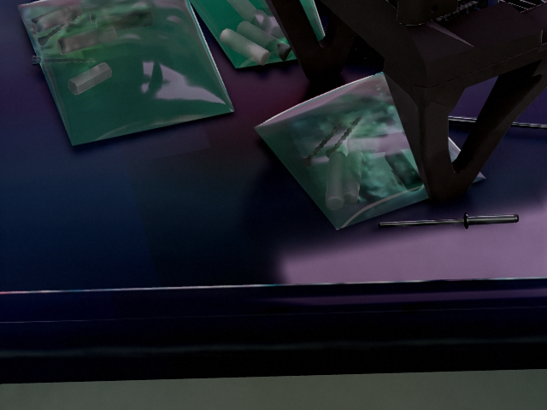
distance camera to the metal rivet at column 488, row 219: 455 millimeters
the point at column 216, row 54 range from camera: 534 millimeters
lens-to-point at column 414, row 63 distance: 392 millimeters
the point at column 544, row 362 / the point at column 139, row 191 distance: 153 millimeters
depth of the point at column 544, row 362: 446 millimeters
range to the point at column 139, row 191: 475 millimeters
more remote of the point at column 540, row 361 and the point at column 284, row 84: the point at column 284, row 84
